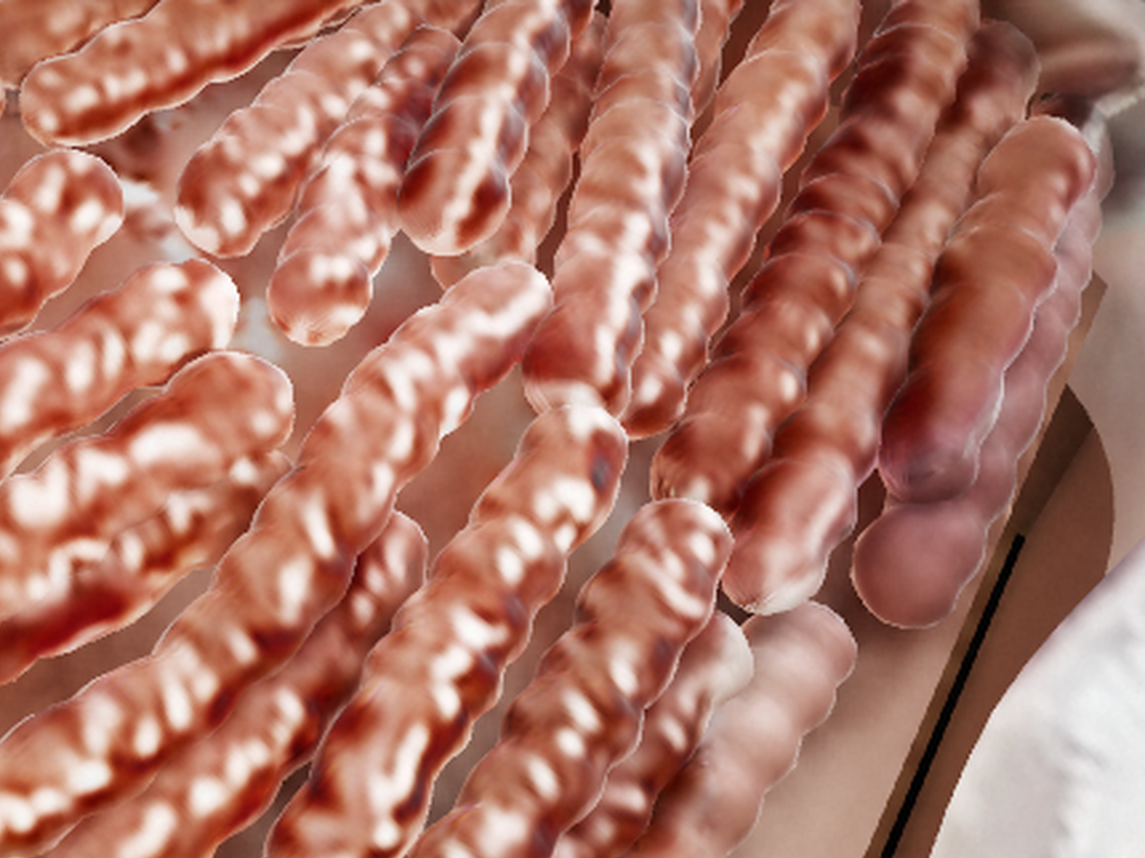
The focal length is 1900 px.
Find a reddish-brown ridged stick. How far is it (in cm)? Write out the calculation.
Pixel: (621, 273)
Opposite edges: (572, 196), (668, 220)
Size in the image = √((668 − 572)² + (220 − 196)²) = 99 px
True size ≈ 1.7 cm
Distance = focal length × true size / size in the image = 1900 × 1.7 / 99 = 32.6 cm
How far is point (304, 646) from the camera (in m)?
0.274
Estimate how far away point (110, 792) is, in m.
0.259
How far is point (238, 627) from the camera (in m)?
0.267
